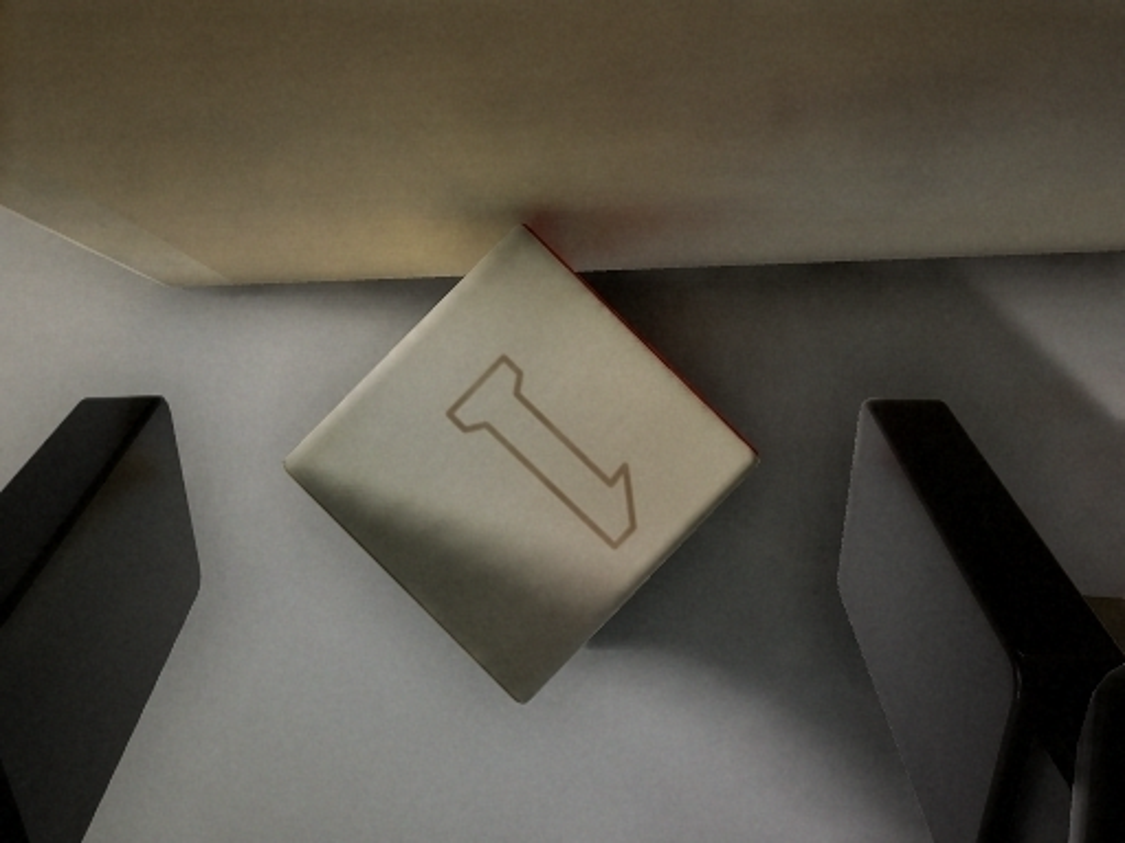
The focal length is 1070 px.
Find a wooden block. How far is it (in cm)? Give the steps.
Location: (515, 554)
Edge pixels: (401, 586), (643, 340)
Size in pixels = sqrt((643 - 401)^2 + (586 - 340)^2) = 345 px
True size ≈ 3.0 cm
Depth = focal length * true size / size in pixels = 1070 * 3.0 / 345 = 9.3 cm
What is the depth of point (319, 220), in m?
0.094
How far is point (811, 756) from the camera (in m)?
0.121
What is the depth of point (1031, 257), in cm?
12.4
